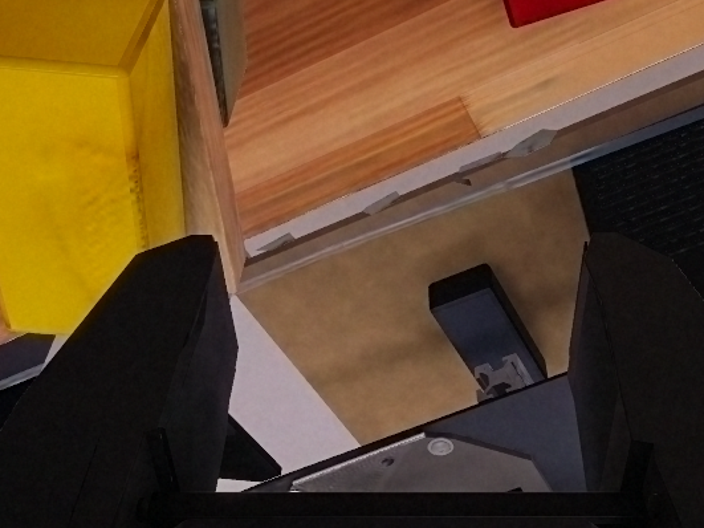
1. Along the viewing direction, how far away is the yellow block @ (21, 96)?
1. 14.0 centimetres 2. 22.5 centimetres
1
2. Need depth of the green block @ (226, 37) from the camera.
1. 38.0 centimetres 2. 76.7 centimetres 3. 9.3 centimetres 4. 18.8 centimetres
4
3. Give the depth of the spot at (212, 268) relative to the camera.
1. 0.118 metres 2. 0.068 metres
1
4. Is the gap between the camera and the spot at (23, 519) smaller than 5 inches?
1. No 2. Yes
2
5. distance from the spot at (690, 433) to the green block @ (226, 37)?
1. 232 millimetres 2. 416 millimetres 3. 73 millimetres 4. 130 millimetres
4
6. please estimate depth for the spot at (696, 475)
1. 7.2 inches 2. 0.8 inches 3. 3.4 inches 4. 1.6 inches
3
